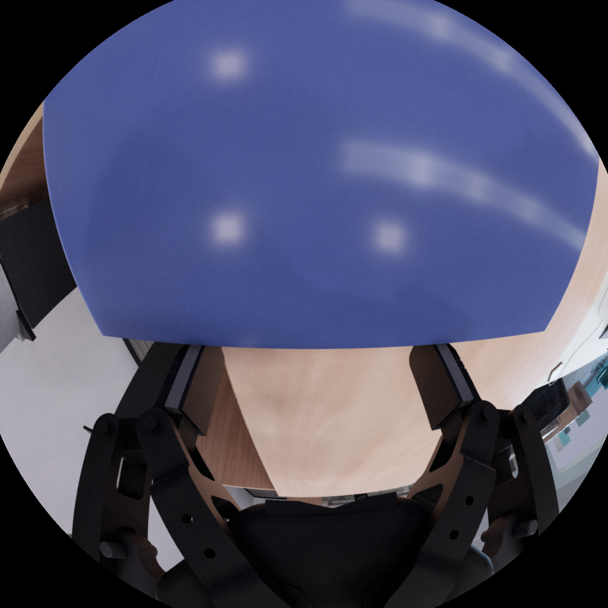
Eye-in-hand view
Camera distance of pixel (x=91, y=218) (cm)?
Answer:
It's about 4.7cm away.
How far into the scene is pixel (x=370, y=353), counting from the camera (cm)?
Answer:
That's 13.3cm.
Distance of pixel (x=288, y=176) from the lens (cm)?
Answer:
4.6cm.
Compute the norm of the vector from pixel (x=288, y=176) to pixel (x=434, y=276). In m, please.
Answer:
0.049m
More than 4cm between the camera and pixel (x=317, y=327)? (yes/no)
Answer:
yes
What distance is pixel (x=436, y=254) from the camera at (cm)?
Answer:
About 5.6cm from the camera.
